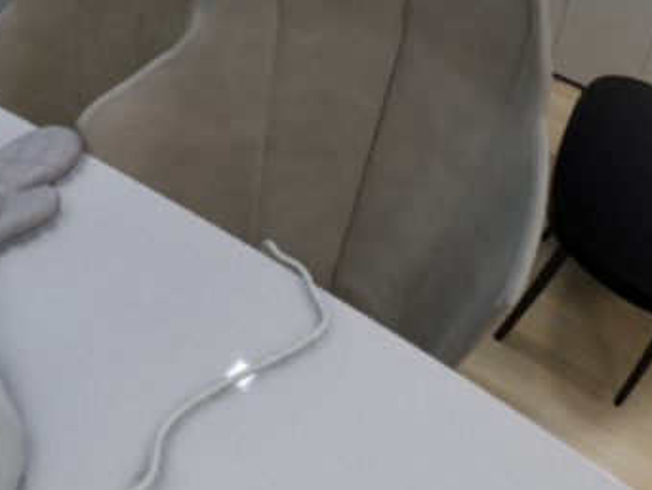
Operator: Between the spot at (x=92, y=50) and the power cord @ (x=159, y=447), how far is it?
(A) 362.4cm
(B) 169.1cm
(C) 78.9cm
(D) 776.7cm
Robot: (C) 78.9cm
Operator: Work out which of the spot at (x=609, y=267) and the power cord @ (x=159, y=447) is closer to the camera.
(A) the spot at (x=609, y=267)
(B) the power cord @ (x=159, y=447)
Robot: (B) the power cord @ (x=159, y=447)
Operator: Check: the spot at (x=286, y=428) nearer than 80cm to camera?
(A) Yes
(B) No
Robot: (A) Yes
Operator: distance from camera to the spot at (x=586, y=147)?
(A) 195.6cm
(B) 70.4cm
(C) 117.3cm
(D) 326.2cm
Robot: (C) 117.3cm
Operator: Say how far the spot at (x=325, y=8) is from the spot at (x=586, y=147).
(A) 90.3cm
(B) 63.7cm
Robot: (A) 90.3cm
Operator: Which is nearest the camera out of the spot at (x=92, y=50) and the spot at (x=325, y=8)?
(A) the spot at (x=92, y=50)
(B) the spot at (x=325, y=8)
Robot: (B) the spot at (x=325, y=8)
Operator: distance camera the spot at (x=492, y=273)
(A) 18.8cm
(B) 46.8cm
(C) 29.7cm
Robot: (B) 46.8cm
Operator: depth from camera for the spot at (x=435, y=193)
(A) 58.2cm
(B) 32.7cm
(C) 184.0cm
(D) 103.5cm
Robot: (A) 58.2cm
